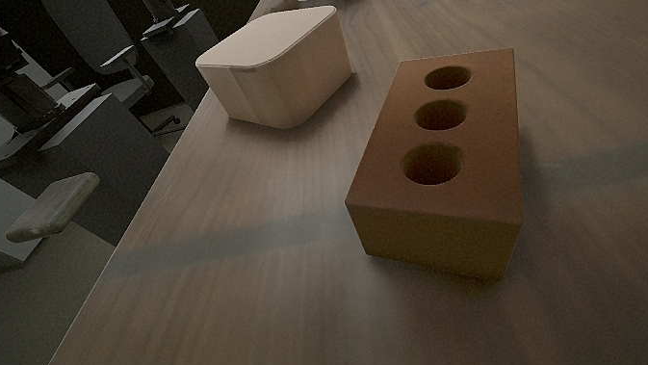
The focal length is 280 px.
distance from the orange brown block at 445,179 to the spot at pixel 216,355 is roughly 12 centimeters
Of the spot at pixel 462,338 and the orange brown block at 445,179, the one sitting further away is the orange brown block at 445,179.
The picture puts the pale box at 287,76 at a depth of 19 centimeters.
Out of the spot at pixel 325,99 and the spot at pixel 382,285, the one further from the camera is the spot at pixel 325,99.
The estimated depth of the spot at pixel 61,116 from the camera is 42 centimeters.
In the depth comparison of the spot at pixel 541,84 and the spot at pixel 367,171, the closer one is the spot at pixel 367,171.
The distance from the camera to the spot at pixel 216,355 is 12 centimeters.
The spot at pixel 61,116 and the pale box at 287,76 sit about 44 centimeters from each other.
